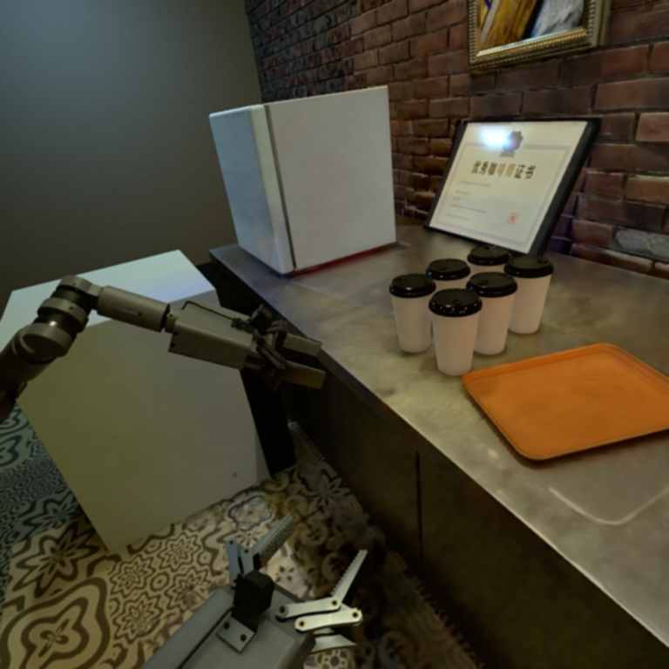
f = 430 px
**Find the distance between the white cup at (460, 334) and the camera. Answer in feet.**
2.4 feet

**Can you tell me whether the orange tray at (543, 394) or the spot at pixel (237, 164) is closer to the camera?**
The orange tray at (543, 394)

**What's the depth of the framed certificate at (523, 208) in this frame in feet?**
4.2 feet

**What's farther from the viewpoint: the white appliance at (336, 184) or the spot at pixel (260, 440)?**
The spot at pixel (260, 440)

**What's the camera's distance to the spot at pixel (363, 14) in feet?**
6.1 feet

